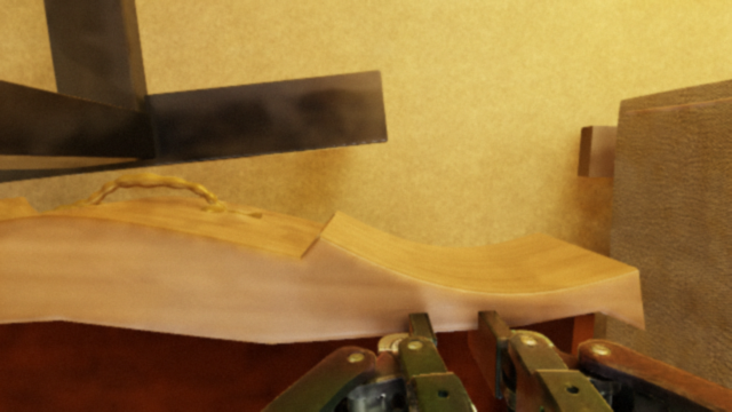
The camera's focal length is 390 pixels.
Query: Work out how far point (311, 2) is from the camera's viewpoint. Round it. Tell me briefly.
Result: From the lens, point (311, 2) is about 54 cm away.
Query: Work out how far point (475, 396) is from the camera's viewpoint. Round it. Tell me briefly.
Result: From the lens, point (475, 396) is about 23 cm away.
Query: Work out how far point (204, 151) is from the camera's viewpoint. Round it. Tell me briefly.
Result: From the lens, point (204, 151) is about 43 cm away.
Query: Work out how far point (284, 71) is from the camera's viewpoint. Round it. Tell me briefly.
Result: From the lens, point (284, 71) is about 55 cm away.
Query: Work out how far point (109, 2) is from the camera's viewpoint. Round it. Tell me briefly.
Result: From the lens, point (109, 2) is about 40 cm away.
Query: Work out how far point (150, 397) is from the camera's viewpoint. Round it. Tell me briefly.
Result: From the lens, point (150, 397) is about 23 cm away.
